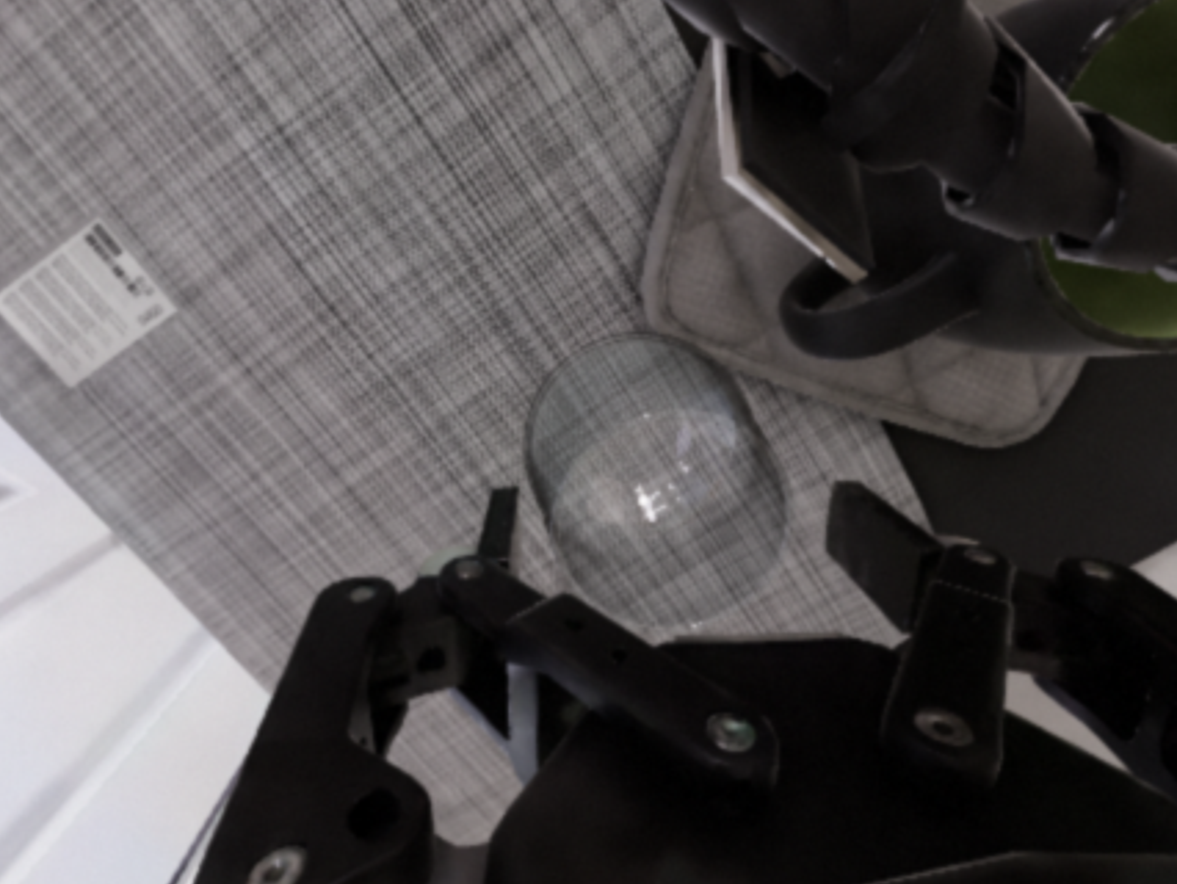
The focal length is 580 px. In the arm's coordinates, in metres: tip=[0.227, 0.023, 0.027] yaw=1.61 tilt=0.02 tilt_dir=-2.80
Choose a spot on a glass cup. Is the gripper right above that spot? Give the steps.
Glass cup: pixel (672, 471)
Where the gripper would land: (626, 410)
Error right in the picture: about 0.021 m
Error up in the picture: about -0.027 m
Picture right, in the arm's axes = (cos(yaw), sin(yaw)) = (cos(1.61), sin(1.61)) = (-0.039, 0.999)
Picture up, in the arm's axes = (-sin(yaw), cos(yaw)) = (-0.999, -0.039)
Move = error right * picture right + error up * picture up = 0.021 * (-0.039, 0.999) + (-0.027) * (-0.999, -0.039) = (0.026, 0.022) m
Goal = tip + move = (0.227, 0.023) + (0.026, 0.022) = (0.253, 0.045) m
Length of the move = sqrt(0.026^2 + 0.022^2) = 0.034 m
Lined up (within 0.02 m)? 0.034 >= 0.02, so no
